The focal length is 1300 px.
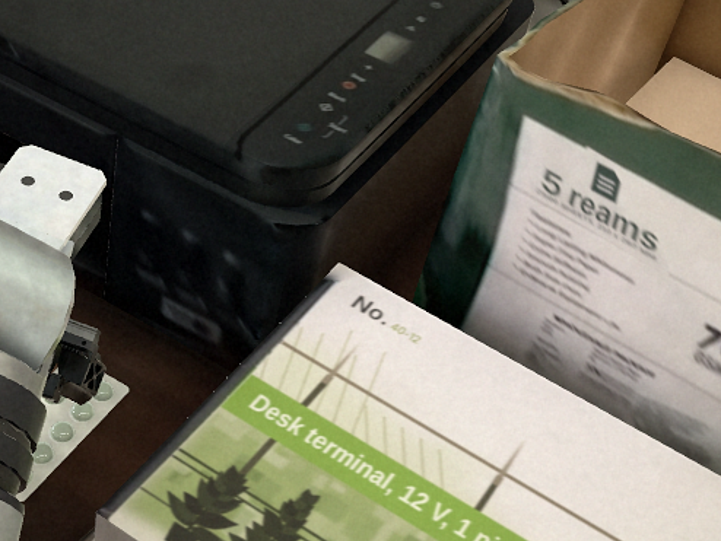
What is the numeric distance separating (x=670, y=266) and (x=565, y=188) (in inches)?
2.56

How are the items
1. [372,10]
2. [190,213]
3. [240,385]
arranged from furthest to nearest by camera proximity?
[372,10]
[190,213]
[240,385]

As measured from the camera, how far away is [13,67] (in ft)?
2.390

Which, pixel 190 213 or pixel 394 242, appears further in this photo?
pixel 394 242

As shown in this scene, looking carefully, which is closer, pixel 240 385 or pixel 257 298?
pixel 240 385

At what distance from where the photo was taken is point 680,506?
650 millimetres

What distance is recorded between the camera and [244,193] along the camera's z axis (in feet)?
2.297

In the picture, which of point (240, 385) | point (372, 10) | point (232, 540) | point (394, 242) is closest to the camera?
point (232, 540)

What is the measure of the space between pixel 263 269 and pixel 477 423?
5.85 inches

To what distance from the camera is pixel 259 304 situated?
739mm

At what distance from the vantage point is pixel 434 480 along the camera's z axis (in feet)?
2.083

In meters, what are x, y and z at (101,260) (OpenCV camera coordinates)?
(-0.162, -0.006, 0.810)

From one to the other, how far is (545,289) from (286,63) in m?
0.194

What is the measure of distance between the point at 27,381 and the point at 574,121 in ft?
1.007

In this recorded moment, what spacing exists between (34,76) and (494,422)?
0.317 m

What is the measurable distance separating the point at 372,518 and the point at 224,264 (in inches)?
7.44

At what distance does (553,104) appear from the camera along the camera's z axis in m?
0.636

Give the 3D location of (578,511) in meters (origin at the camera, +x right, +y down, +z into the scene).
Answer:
(0.107, 0.118, 0.637)

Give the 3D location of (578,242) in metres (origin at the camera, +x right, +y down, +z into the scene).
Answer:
(0.113, -0.014, 0.675)

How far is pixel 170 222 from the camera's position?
0.734 m

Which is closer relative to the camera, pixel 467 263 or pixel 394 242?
pixel 467 263

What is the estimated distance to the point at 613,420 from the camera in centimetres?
68.3

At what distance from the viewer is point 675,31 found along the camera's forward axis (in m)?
0.924
